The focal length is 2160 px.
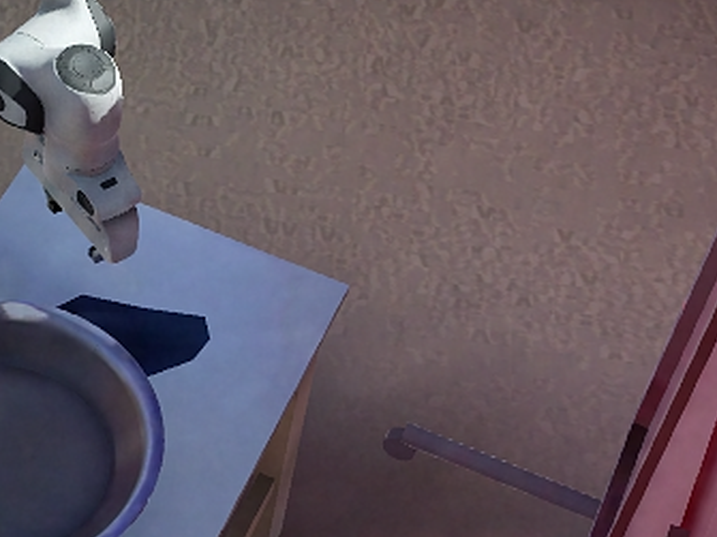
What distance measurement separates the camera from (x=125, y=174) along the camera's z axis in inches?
99.69

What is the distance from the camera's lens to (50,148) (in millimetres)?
2507

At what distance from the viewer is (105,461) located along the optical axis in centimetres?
258.3

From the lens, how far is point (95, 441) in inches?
102.28

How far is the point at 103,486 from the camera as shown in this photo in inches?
100.78

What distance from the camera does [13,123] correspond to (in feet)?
8.18

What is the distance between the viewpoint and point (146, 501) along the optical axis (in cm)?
249.0

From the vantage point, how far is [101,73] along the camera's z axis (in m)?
2.43
